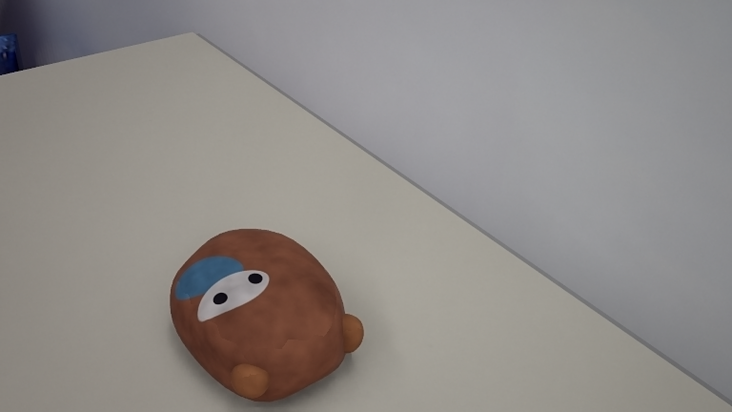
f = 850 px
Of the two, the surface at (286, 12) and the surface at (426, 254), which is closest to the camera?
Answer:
the surface at (426, 254)
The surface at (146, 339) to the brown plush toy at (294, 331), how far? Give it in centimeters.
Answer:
9.5 cm
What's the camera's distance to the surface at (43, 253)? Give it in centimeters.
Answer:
48.0 cm
